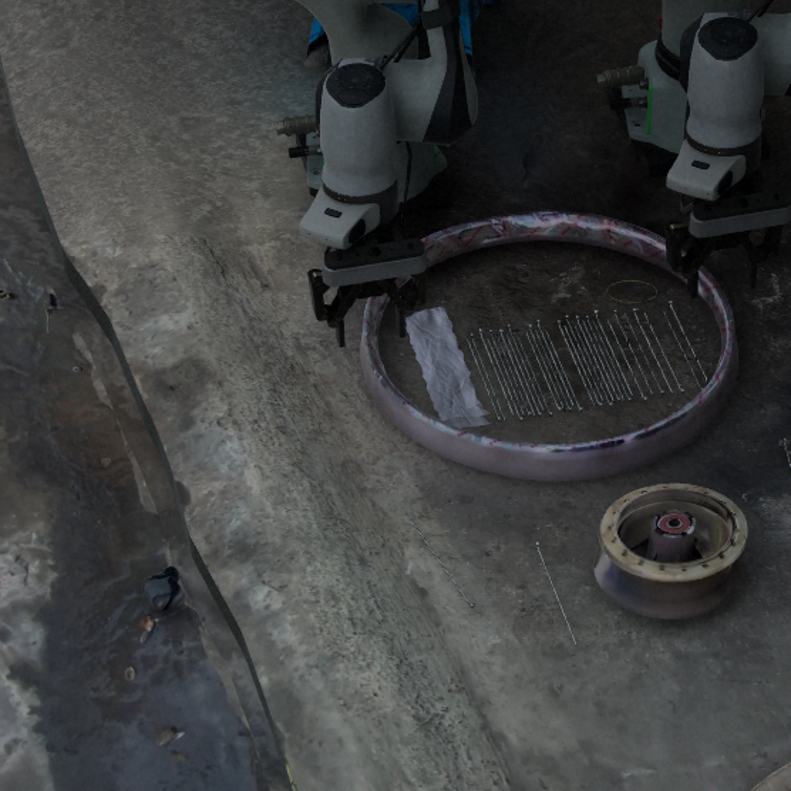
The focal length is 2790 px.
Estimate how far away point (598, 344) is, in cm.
345.2
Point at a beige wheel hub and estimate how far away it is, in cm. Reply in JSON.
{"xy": [655, 537], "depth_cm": 308.7}
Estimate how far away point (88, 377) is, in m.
3.478
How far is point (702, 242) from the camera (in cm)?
337.7
